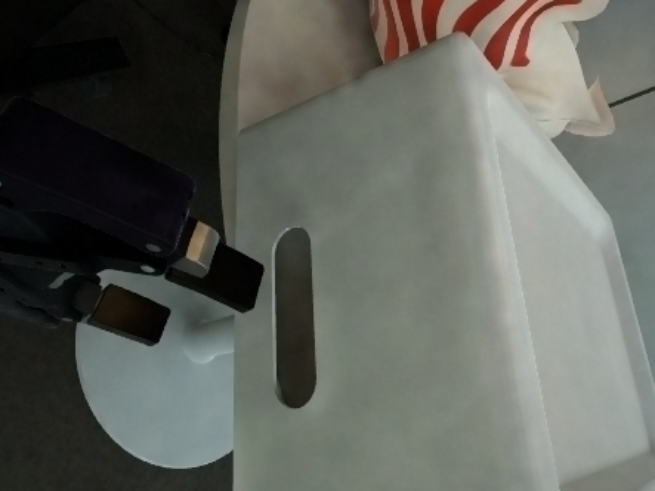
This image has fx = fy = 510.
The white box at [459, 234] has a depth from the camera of 23.2 centimeters.
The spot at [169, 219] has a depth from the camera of 16.5 centimeters.
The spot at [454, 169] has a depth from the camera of 24.3 centimeters.
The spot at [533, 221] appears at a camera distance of 31.6 centimeters.
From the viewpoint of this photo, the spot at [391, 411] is 22.9 centimeters away.
